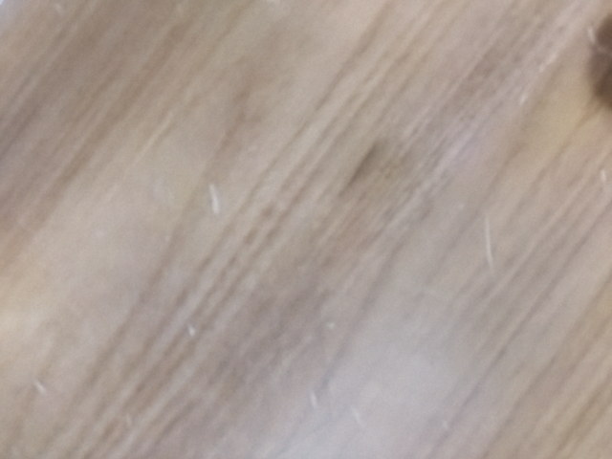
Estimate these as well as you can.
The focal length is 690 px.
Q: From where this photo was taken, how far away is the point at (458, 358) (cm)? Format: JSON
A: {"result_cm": 21.9}
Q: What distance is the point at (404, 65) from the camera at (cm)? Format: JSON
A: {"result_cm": 22.0}
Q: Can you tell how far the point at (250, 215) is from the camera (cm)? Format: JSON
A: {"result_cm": 22.1}
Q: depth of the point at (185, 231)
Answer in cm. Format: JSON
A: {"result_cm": 22.2}
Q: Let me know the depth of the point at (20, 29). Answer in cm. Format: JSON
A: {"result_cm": 22.4}
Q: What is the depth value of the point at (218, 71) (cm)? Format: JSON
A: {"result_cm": 22.2}
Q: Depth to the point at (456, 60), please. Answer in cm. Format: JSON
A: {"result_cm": 22.0}
